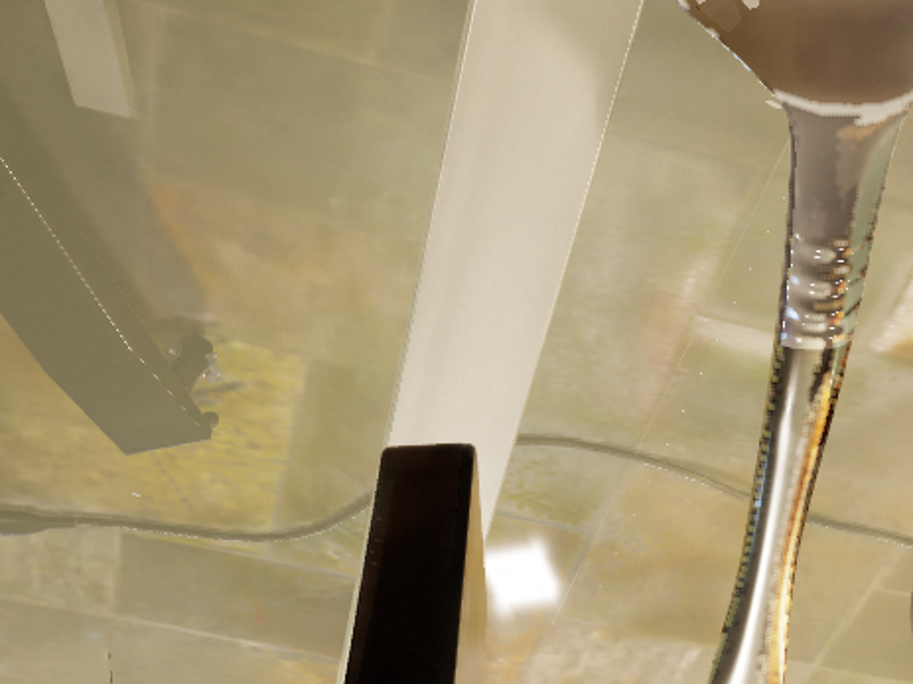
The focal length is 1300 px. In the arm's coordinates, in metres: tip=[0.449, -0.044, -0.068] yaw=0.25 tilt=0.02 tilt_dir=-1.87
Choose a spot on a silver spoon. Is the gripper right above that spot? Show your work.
Silver spoon: at (856, 123)
Going straight down, the gripper lands at: (688, 330)
Offset right in the picture ≈ 0.010 m
Offset up in the picture ≈ 0.031 m
Picture right, in the arm's axes = (cos(yaw), sin(yaw)) = (cos(0.25), sin(0.25)) = (0.969, 0.247)
Picture up, in the arm's axes = (-sin(yaw), cos(yaw)) = (-0.247, 0.969)
Move = offset right × picture right + offset up × picture up = 0.010 × (0.969, 0.247) + 0.031 × (-0.247, 0.969) = (0.002, 0.033) m
New position = tip + move = (0.449, -0.044) + (0.002, 0.033) = (0.451, -0.011) m
Distance to move = √(0.002² + 0.033²) = 0.033 m
Lined up (within 0.02 m)? 0.033 ≥ 0.02, so no
